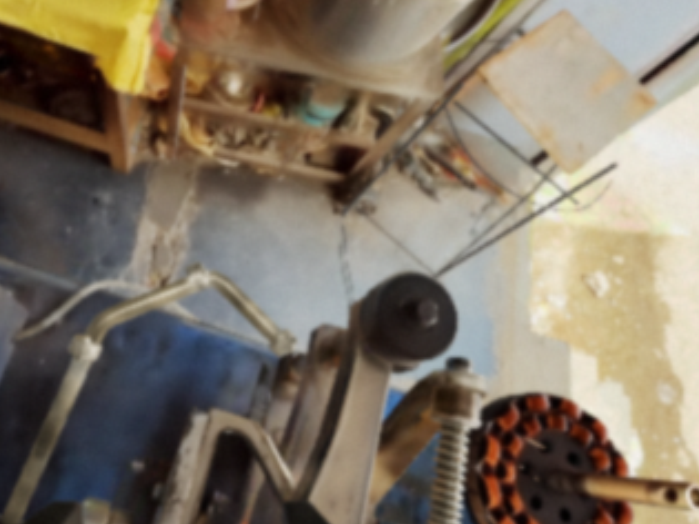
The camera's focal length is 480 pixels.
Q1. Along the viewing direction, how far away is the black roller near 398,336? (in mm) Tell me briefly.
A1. The black roller near 398,336 lies at roughly 181 millimeters from the camera.

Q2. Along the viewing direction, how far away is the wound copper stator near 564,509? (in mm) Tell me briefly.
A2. The wound copper stator near 564,509 lies at roughly 391 millimeters from the camera.

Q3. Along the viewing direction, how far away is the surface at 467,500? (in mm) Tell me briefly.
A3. The surface at 467,500 lies at roughly 376 millimeters from the camera.

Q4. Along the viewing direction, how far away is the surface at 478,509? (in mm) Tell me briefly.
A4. The surface at 478,509 lies at roughly 366 millimeters from the camera.

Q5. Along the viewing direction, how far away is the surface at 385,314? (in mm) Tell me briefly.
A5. The surface at 385,314 lies at roughly 182 millimeters from the camera.

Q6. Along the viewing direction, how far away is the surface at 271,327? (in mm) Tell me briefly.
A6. The surface at 271,327 lies at roughly 185 millimeters from the camera.

